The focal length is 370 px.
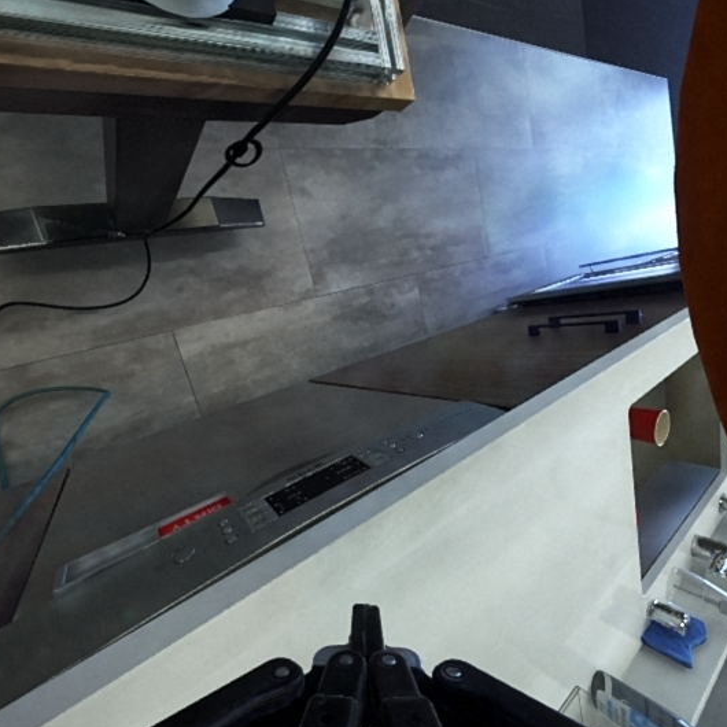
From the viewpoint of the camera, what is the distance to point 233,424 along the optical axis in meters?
0.82

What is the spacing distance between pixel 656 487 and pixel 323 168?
1.39 m

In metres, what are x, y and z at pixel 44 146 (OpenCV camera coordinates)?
(-0.732, -0.496, 0.870)

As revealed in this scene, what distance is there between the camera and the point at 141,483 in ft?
1.93

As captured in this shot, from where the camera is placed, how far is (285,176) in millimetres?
1195

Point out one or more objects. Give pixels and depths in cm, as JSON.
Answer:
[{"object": "dishwasher door", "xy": [313, 432], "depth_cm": 63.7}, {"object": "flat dark panel", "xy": [596, 285], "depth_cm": 138.9}, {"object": "black power cord", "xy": [309, 70], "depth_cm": 40.3}, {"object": "blue sponge", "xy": [676, 652], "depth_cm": 68.1}]

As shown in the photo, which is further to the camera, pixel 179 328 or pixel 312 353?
pixel 312 353

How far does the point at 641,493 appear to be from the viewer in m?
1.02

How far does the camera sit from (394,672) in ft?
0.33

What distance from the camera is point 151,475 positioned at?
2.022 feet

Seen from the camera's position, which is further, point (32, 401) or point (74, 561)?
point (32, 401)

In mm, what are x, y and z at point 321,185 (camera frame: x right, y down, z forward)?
(-141, -586, 1265)

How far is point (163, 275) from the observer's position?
1007 millimetres

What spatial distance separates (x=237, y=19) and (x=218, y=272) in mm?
787

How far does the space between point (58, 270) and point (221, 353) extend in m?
0.41

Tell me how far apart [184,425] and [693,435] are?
1406 millimetres

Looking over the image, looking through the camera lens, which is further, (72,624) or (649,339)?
(649,339)

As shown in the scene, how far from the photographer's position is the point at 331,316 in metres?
1.29
